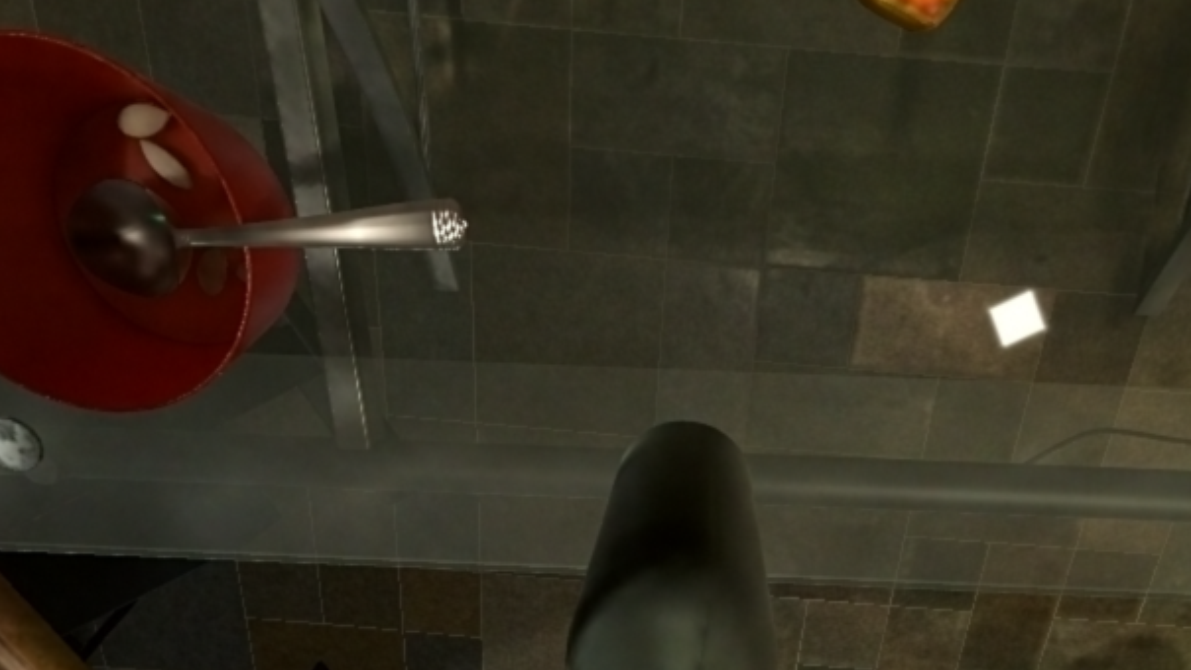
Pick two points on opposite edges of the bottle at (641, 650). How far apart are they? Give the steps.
Real size ≈ 4.6 cm
Opposite edges: (565, 654), (777, 643)
Apparent size = sqrt((777 - 565)^2 + (654 - 643)^2) = 212 px
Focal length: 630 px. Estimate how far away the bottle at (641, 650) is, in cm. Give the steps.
Depth = focal length * real size / apparent size = 630 * 4.6 / 212 = 13.7 cm
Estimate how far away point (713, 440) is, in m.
0.21
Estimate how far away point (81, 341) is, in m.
0.24
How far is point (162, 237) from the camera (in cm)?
24.4
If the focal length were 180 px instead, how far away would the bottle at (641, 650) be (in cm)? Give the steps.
Depth = focal length * real size / apparent size = 180 * 4.6 / 212 = 3.9 cm
